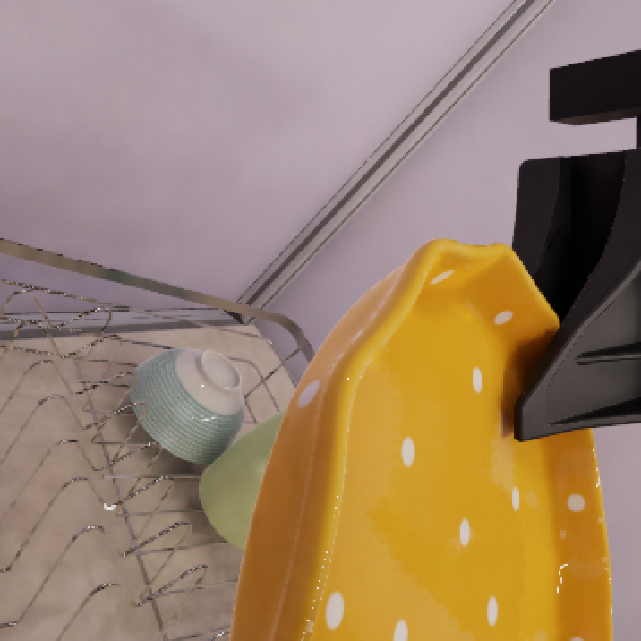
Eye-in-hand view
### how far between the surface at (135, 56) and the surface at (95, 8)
5.7 cm

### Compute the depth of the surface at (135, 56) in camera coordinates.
48.0 cm

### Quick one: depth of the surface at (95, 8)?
42.6 cm

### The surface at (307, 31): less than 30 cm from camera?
no

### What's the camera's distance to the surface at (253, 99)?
61.0 cm

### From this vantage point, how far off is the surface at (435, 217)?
85.7 cm

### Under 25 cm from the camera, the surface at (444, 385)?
yes

